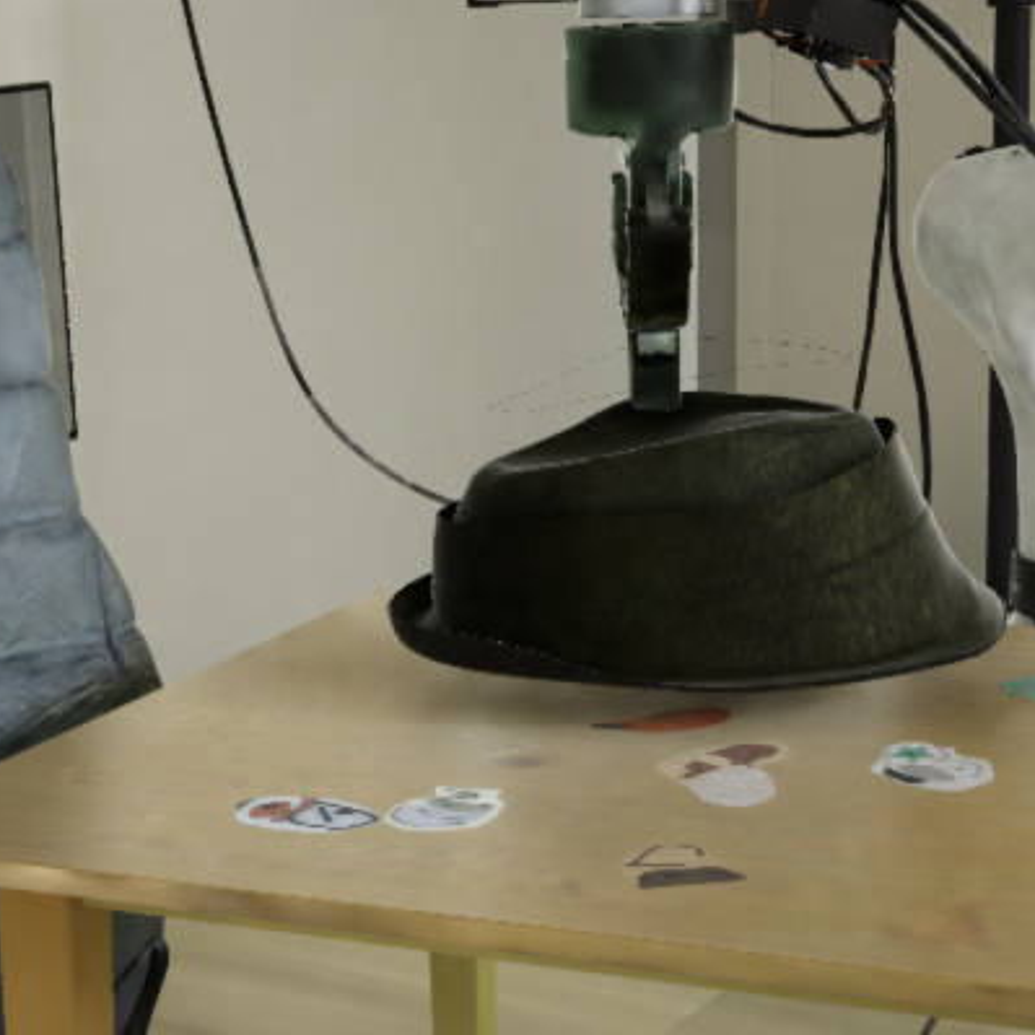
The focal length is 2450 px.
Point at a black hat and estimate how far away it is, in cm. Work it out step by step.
Pixel: (592, 595)
Edge pixels: (433, 540), (943, 540)
Span in the image = 943 - 433 = 510 px
Physical span ≈ 22.2 cm
Depth = focal length · physical span / span in the image = 2450 · 22.2 / 510 = 106.6 cm
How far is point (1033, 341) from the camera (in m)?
1.458
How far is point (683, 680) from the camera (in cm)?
101.8
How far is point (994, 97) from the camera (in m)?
1.010
